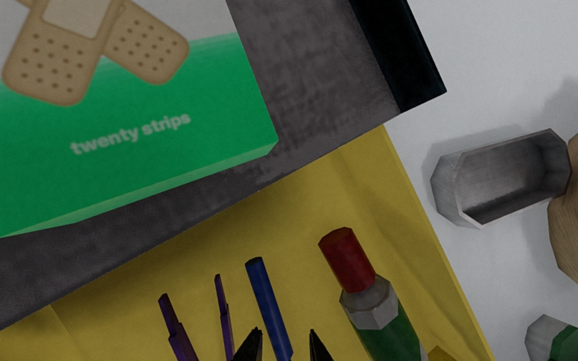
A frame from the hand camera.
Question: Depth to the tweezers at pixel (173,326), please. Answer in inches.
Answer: 4.4

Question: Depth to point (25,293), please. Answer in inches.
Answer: 2.4

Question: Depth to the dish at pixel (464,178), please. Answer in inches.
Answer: 7.0

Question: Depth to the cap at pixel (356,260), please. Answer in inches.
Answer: 4.7

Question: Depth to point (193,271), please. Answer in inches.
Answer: 4.9

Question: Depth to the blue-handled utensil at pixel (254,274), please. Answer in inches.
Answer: 4.8

